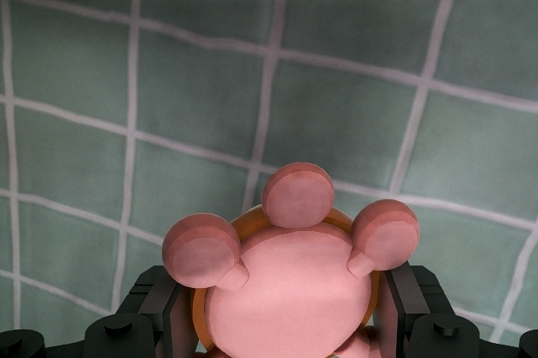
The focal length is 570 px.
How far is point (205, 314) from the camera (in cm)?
13.1
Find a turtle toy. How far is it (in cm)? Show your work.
Pixel: (307, 303)
Edges: (162, 261), (406, 261)
Span in the image = 406 - 162 = 244 px
Real span ≈ 5.4 cm
Depth = focal length · real span / span in the image = 570 · 5.4 / 244 = 12.6 cm
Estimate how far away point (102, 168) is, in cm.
20.9
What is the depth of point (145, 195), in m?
0.21
